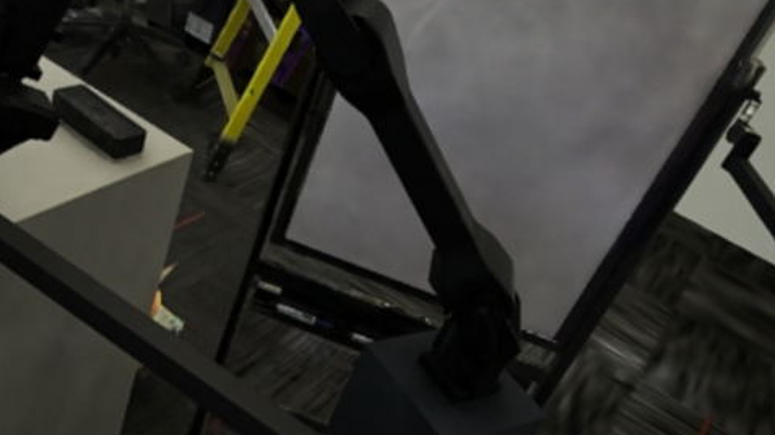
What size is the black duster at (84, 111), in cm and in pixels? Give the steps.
Physical span: about 13.1 cm
Endpoints: (54, 89), (140, 152)
Span in pixels = sqrt((140 - 54)^2 + (152 - 89)^2) = 107 px
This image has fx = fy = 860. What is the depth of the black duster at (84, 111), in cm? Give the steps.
Depth = focal length * physical span / span in pixels = 860 * 13.1 / 107 = 105.3 cm
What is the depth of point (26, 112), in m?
0.716
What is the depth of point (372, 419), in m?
0.878
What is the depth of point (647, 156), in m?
1.414
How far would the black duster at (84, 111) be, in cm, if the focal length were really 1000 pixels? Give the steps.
Depth = focal length * physical span / span in pixels = 1000 * 13.1 / 107 = 122.4 cm
